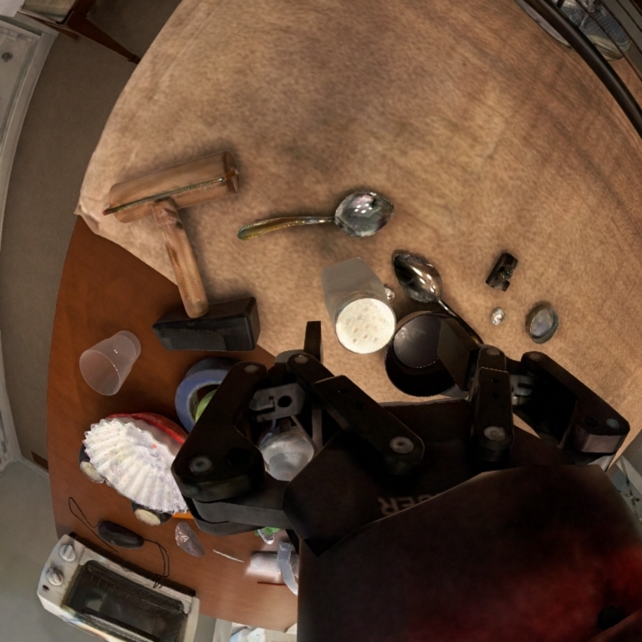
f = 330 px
What's the distance from my viewpoint to the black computer mouse at (123, 534)? Use a full sentence.
Answer:
From where the picture was taken, the black computer mouse at (123, 534) is about 45.9 centimetres away.
Which is further off, the white toaster oven at (101, 601) or the black block at (176, 334)? Use a full sentence.
Answer:
Of the two, the white toaster oven at (101, 601) and the black block at (176, 334), the farther is the white toaster oven.
What distance is the black shoe rack at (615, 93) from the camera at? Use a full sentence.
Answer:
In camera coordinates, the black shoe rack at (615, 93) has a depth of 11.3 centimetres.
How much greater is the camera distance to the white fluted dish at (127, 457) than to the clear small cup at (107, 379)? Use a full sentence.
Answer:
The depth of the white fluted dish at (127, 457) exceeds that of the clear small cup at (107, 379) by 6.2 centimetres.
Range to point (170, 481)? Use a full sentence.
Answer:
The distance from the camera to point (170, 481) comes out to 36.6 centimetres.
